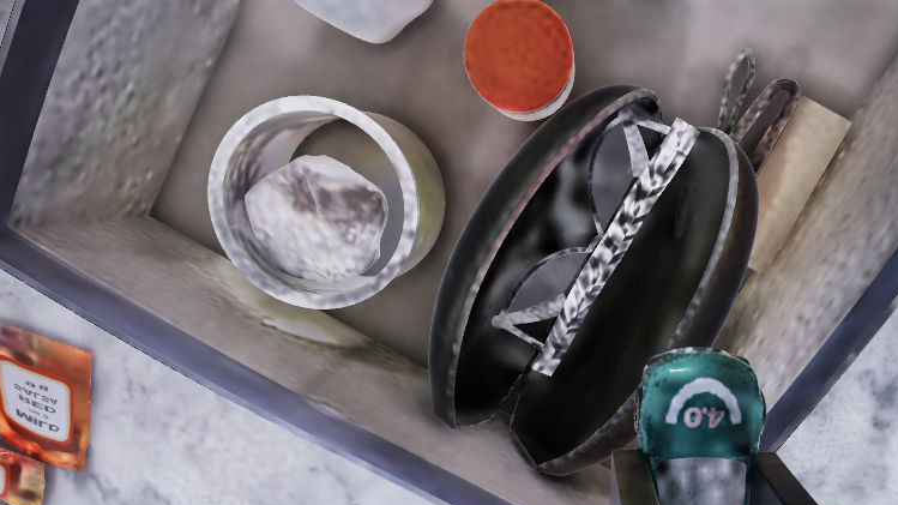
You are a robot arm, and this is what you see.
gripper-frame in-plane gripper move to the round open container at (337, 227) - 11.8 centimeters to the left and 4.8 centimeters up
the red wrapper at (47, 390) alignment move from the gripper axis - 28.3 centimeters to the left and 3.6 centimeters down
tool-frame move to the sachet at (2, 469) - 30.9 centimeters to the left, 7.7 centimeters down and 19.5 centimeters forward
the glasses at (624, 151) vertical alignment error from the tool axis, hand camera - 7.9 centimeters up
